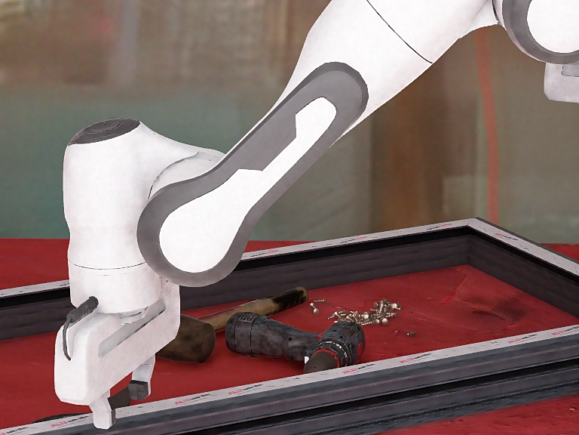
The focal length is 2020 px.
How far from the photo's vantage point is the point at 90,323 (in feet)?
6.348

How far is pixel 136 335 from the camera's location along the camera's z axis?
2.007 metres

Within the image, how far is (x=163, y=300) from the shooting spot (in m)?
2.059

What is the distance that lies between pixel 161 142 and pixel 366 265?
3.225 ft

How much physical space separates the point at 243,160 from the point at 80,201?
0.184 m

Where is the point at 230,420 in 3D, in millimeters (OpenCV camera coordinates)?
(-66, 225, 2245)

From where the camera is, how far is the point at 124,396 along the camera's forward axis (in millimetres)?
2422

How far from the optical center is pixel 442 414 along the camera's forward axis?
7.707 ft

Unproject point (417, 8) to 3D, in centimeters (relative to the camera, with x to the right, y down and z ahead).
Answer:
(11.7, -19.0, 184.4)

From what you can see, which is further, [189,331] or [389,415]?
[189,331]

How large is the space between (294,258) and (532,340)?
1.675ft

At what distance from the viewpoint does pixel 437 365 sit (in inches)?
92.92

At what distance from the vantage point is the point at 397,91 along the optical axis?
1.888 metres

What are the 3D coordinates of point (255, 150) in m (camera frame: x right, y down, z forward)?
(-0.031, -0.061, 1.837)

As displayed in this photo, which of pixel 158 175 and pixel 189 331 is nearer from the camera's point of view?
pixel 158 175

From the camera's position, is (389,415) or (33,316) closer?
(389,415)

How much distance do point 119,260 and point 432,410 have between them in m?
0.565

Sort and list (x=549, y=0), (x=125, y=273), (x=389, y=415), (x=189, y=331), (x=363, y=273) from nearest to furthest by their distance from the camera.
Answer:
(x=549, y=0), (x=125, y=273), (x=389, y=415), (x=189, y=331), (x=363, y=273)

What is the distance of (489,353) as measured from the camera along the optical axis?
239.1 cm

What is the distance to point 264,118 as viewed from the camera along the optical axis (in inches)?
72.58

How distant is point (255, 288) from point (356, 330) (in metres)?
0.321

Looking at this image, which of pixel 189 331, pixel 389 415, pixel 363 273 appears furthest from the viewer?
pixel 363 273

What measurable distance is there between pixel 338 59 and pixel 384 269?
3.516 ft
